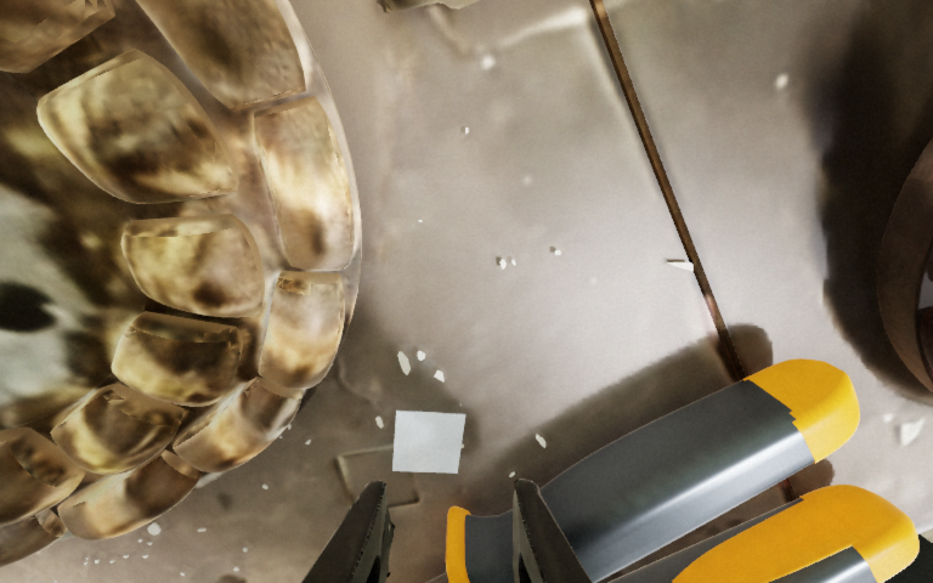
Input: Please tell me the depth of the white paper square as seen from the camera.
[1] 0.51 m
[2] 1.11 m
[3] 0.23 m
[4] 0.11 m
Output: [4] 0.11 m
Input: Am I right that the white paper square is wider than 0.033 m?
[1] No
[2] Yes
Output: [1] No
